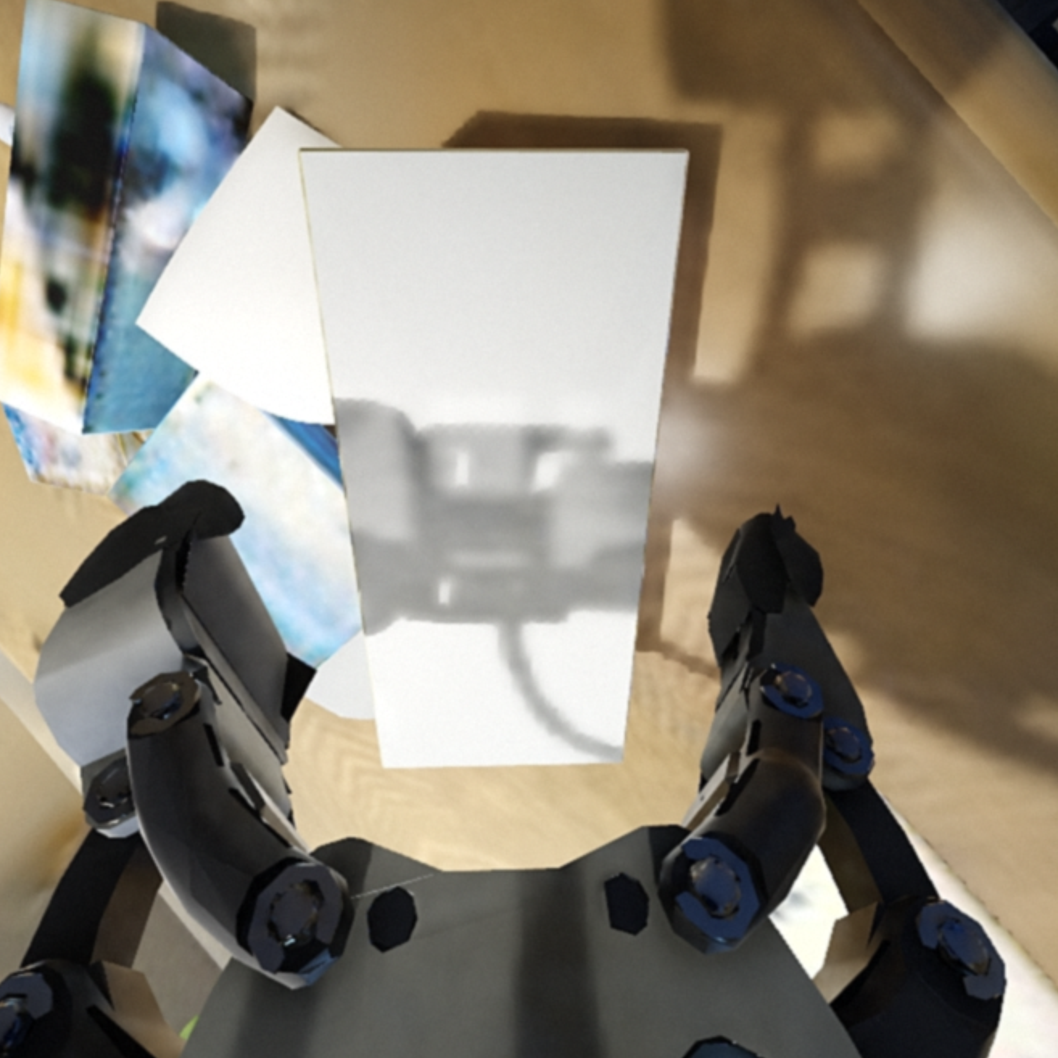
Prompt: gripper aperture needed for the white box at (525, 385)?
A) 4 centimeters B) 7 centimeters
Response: B

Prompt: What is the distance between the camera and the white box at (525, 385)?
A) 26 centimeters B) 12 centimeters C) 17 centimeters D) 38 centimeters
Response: B

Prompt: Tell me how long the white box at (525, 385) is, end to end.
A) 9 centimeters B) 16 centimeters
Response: B

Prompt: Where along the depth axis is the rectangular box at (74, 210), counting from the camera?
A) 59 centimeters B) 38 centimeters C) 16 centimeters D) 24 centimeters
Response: C

